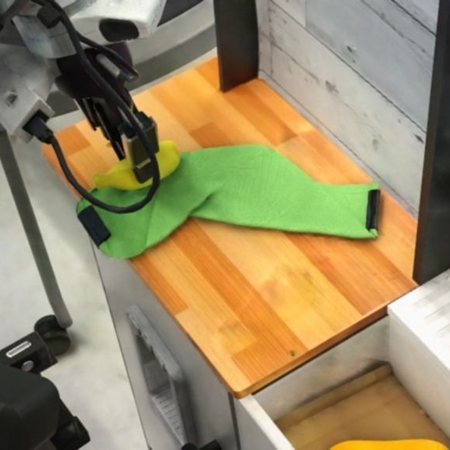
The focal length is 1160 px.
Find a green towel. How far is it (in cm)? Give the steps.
Position in the image: (219, 178)
Edges: (75, 210), (378, 185)
Span in pixels = sqrt((378 - 75)**2 + (210 - 185)**2) = 304 px
Actual span ~ 29.8 cm
Depth = focal length * actual span / span in pixels = 1160 * 29.8 / 304 = 113.7 cm
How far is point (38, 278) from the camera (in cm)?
186.2
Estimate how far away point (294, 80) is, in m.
1.204
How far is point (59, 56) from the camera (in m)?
0.978
